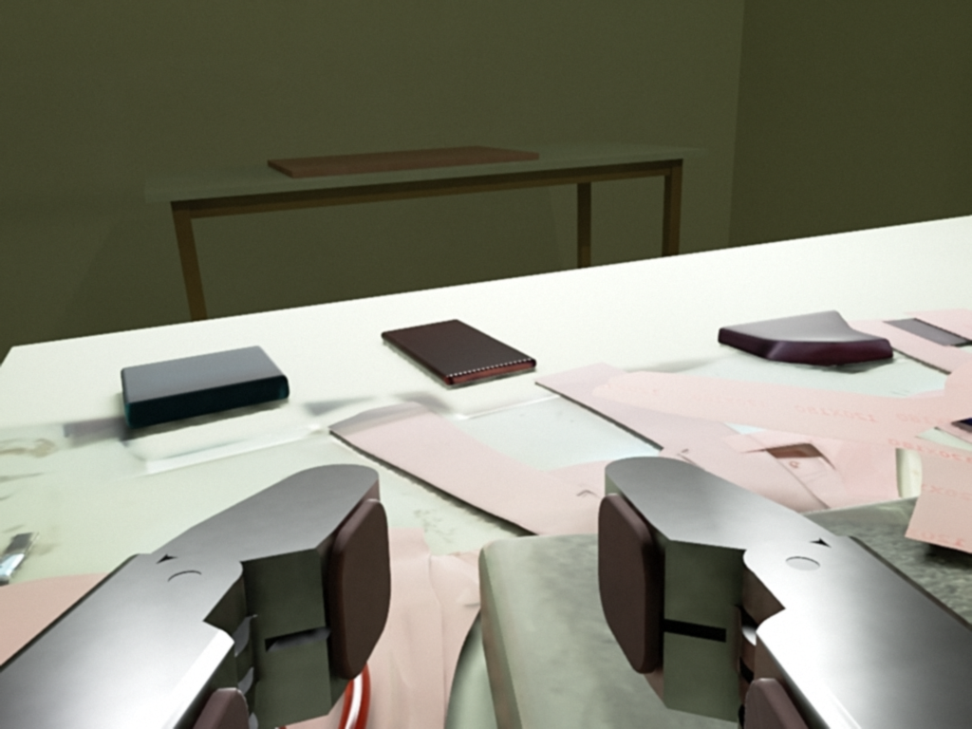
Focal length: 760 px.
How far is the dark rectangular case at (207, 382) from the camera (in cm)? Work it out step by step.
Real size ≈ 10.8 cm
Endpoints: (123, 399), (279, 368)
Apparent size = sqrt((279 - 123)^2 + (399 - 368)^2) = 159 px
Distance = focal length * real size / apparent size = 760 * 10.8 / 159 = 51.6 cm
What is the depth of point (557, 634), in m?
0.229
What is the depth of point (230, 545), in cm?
13.5
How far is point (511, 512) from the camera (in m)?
0.388
